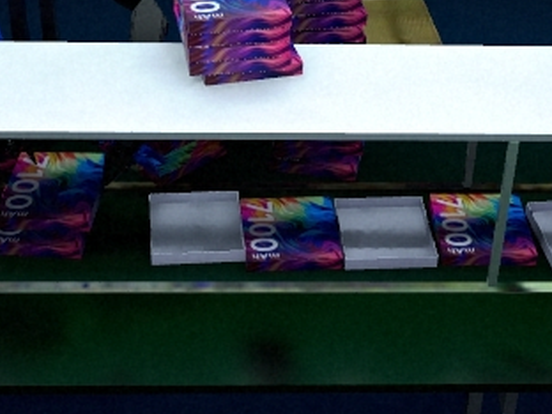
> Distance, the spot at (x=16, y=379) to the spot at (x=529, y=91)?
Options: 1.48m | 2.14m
1.48m
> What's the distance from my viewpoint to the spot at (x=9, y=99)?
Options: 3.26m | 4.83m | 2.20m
3.26m
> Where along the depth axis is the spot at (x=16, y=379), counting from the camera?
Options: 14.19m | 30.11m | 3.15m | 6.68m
3.15m
